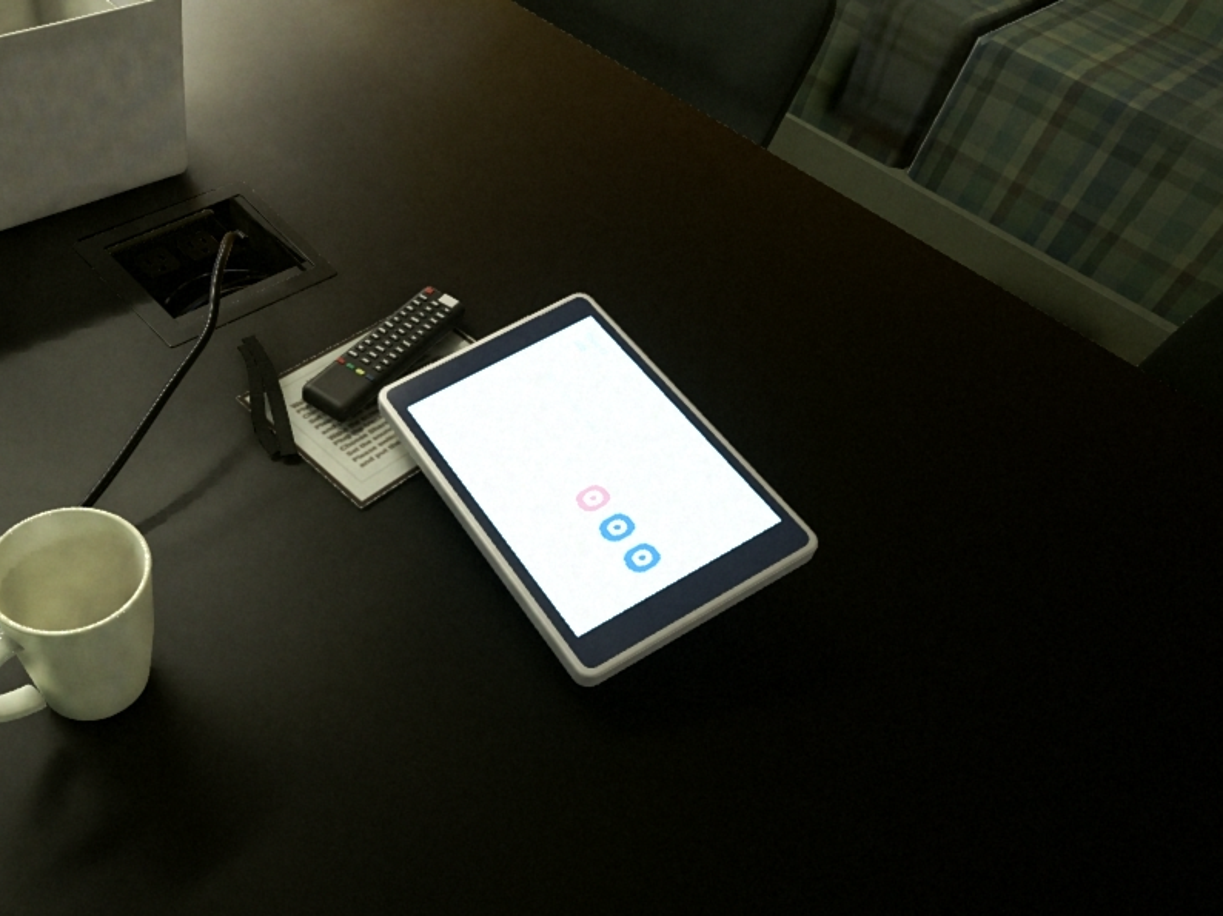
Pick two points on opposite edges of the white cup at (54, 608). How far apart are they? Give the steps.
Actual size ≈ 11.5 cm
Edge pixels: (54, 509), (54, 710)
Size in the image = 710 − 509 = 201 px
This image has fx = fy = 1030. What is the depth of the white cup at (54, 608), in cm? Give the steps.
Depth = focal length × actual size / size in the image = 1030 × 11.5 / 201 = 58.9 cm
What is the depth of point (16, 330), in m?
0.785
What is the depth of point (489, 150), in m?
1.037
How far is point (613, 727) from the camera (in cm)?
63.8
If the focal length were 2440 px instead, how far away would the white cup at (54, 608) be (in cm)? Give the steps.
Depth = focal length × actual size / size in the image = 2440 × 11.5 / 201 = 139.6 cm
